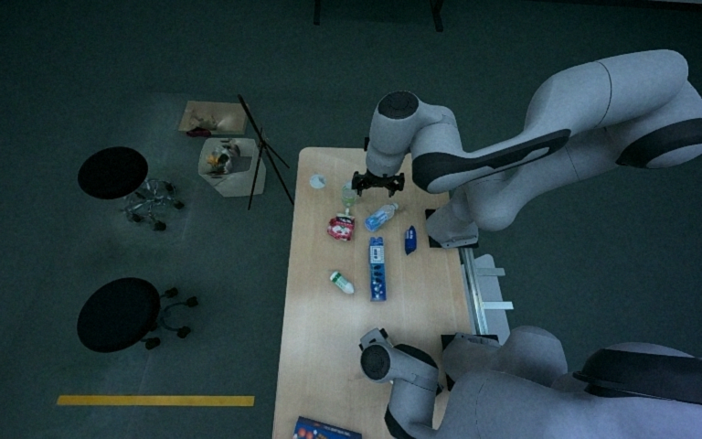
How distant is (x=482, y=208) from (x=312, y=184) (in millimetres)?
700

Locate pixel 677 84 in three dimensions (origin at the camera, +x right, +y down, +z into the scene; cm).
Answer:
(48.5, -20.0, 35.3)

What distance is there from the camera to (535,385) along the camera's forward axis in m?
0.30

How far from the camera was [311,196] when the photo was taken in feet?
3.50

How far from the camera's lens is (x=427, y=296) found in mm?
925

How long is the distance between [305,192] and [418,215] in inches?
20.19

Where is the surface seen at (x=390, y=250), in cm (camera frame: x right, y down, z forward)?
(16.5, 12.7, 98.9)

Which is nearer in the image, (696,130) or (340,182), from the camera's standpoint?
(696,130)

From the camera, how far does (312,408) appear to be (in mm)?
773

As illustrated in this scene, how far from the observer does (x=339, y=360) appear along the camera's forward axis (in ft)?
2.72

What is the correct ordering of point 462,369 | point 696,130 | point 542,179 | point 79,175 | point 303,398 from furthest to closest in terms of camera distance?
point 79,175 > point 303,398 > point 462,369 > point 542,179 > point 696,130

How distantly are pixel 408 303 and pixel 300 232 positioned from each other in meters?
0.51

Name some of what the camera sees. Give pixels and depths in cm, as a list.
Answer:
- blue cookie package (377, 265): 91.1 cm
- stool (114, 167): 126.1 cm
- clear bottle (375, 219): 97.2 cm

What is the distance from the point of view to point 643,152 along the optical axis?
417 mm

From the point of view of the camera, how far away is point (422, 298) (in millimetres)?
921

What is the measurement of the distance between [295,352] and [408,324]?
0.42 meters

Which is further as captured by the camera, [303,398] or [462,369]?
[303,398]

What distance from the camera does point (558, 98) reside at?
387 millimetres
